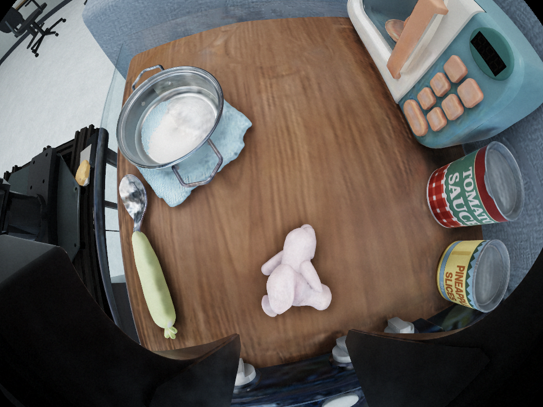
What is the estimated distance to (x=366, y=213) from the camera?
0.187 m

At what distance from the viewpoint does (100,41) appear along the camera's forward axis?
0.239 meters

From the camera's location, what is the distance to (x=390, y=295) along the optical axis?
176mm

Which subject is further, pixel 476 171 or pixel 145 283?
pixel 145 283

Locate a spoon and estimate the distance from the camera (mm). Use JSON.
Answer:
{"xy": [150, 284], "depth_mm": 160}

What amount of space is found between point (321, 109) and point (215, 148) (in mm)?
111

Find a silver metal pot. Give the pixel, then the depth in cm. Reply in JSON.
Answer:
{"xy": [185, 122], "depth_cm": 19.1}

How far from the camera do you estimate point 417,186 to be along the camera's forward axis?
19.1cm

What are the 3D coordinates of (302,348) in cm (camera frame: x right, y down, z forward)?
(2.7, 12.8, 16.9)

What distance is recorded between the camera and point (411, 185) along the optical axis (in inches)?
7.53

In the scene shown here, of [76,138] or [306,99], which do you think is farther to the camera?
[76,138]

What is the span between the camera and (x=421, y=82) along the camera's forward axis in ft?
0.489

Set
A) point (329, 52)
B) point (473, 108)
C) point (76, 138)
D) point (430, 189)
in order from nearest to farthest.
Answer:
point (473, 108) < point (430, 189) < point (329, 52) < point (76, 138)

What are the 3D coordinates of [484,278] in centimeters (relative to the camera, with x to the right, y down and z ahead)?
(19.1, 6.7, 12.9)

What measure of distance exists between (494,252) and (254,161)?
0.804 feet

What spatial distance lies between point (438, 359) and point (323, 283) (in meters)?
0.142

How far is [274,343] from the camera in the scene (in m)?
0.170

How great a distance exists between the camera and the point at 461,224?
0.515ft

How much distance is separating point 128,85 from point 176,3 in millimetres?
172

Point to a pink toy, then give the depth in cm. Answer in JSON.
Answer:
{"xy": [298, 290], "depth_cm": 15.2}
